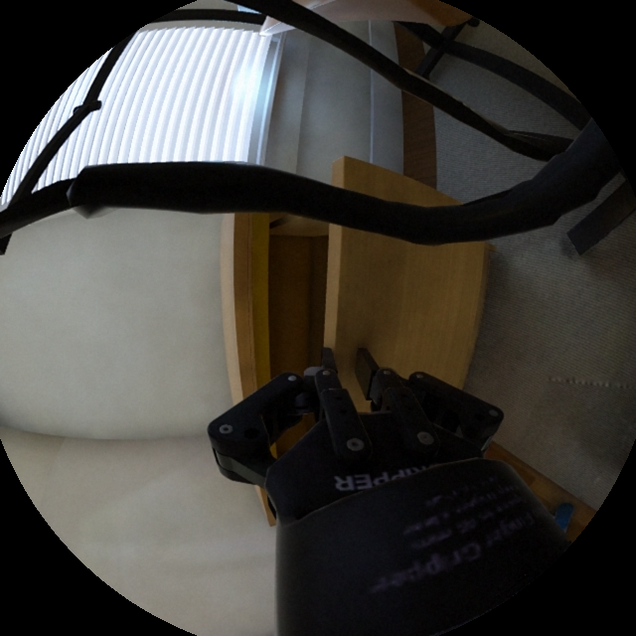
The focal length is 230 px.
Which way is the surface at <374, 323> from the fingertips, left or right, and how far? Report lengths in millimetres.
right: 23 mm
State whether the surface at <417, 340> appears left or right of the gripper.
right
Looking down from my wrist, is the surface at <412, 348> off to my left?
no
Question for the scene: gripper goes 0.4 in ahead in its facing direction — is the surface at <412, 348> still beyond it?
yes
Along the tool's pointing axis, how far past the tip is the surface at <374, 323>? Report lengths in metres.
0.006 m
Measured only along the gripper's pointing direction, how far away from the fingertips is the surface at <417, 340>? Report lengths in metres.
0.027 m
